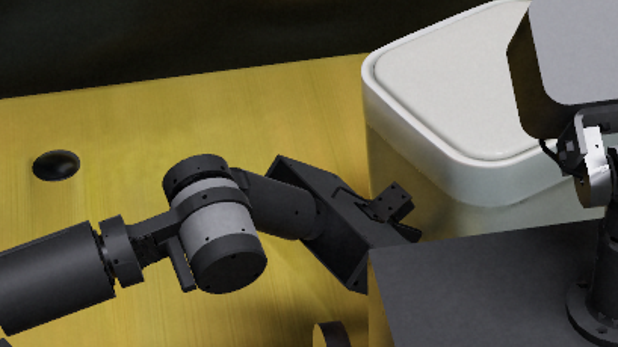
Operator: Checking: how far is the spot at (565, 288) from my camera right now? Round it. Say it as you would aloud.
Robot: Three feet.
Operator: I'd like to know how much farther the spot at (422, 9) is than the spot at (30, 343) from where the camera is. Round it. Say it as you would aloud.
Robot: One foot.
Operator: When you look at this photo, can you tell me which of the two, the spot at (121, 156) or the spot at (559, 35), is positioned farther away from the camera that took it?
Robot: The spot at (121, 156).
Operator: how far between the spot at (422, 9) and the spot at (145, 248)
Round it. Say it as you would aloud.
Robot: Three feet.
Operator: The spot at (145, 248) — depth? Round it. Say it as you would aloud.
Robot: Four feet.
Operator: Checking: how far is the spot at (295, 341) from my camera right now? Round it. Say it as you would aloud.
Robot: Five feet.
Operator: Estimate the distance that separates the spot at (121, 156) and the spot at (30, 343). Round it. Say it as you would aloud.
Robot: One foot.
